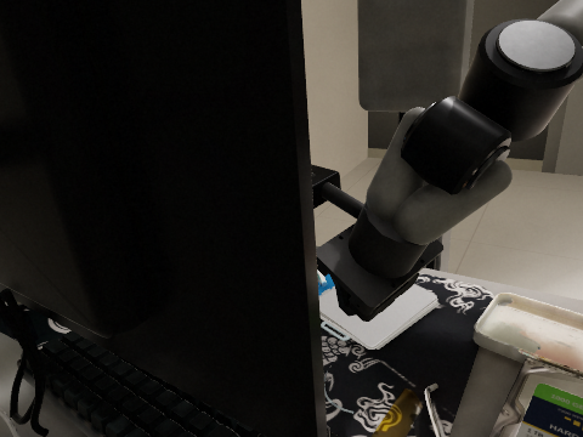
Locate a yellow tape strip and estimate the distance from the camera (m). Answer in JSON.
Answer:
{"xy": [406, 416], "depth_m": 0.354}

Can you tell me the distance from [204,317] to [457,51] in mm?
631

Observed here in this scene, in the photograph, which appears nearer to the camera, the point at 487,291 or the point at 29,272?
the point at 29,272

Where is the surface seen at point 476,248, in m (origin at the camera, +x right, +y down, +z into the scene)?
(0.841, 0.136, 2.107)

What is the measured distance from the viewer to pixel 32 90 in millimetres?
192

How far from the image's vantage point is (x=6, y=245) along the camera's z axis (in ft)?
0.890

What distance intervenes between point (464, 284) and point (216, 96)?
1.378 ft

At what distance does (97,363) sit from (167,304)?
18.8 centimetres

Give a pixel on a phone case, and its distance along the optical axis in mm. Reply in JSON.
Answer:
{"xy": [537, 338], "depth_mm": 419}

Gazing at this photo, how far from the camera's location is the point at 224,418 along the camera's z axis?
12.79 inches

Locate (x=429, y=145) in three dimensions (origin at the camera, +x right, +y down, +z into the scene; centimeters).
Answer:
(9.1, -4.9, 30.5)

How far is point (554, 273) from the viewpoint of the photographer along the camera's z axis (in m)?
1.882

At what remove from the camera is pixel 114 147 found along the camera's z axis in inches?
8.65

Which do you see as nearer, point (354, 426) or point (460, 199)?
point (460, 199)

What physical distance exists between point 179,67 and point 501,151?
216 millimetres

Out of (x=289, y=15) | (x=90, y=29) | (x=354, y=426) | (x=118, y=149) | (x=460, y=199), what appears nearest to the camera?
(x=289, y=15)

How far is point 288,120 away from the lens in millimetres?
158

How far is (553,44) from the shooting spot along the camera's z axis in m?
0.291

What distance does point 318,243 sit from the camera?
2258 millimetres
